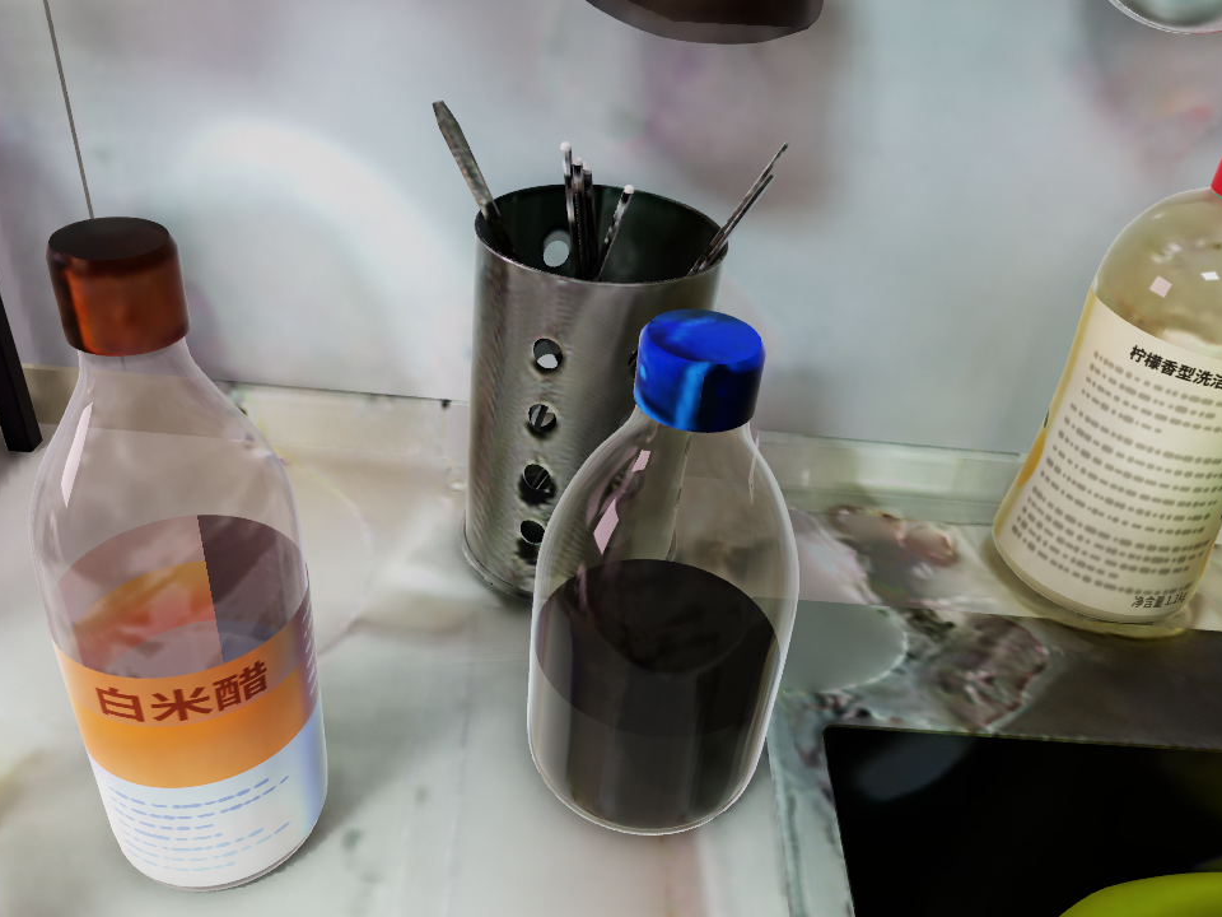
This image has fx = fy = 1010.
The real width of the clear bottle at (668, 549) is roughly 84 millimetres.
The distance between the lens and the bottle at (176, 517) is 250 millimetres.
The range from the camera to the dish soap pump bottle at (1158, 381) is 412 millimetres.
The 3D distance between the dish soap pump bottle at (1158, 381) and the clear bottle at (668, 549) comes to 239 millimetres.
